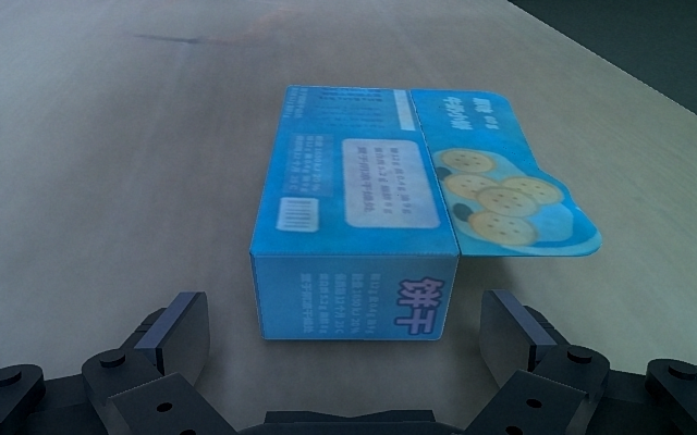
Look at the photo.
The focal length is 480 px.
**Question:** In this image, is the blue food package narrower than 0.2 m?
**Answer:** Yes

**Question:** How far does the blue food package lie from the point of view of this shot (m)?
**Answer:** 0.169 m

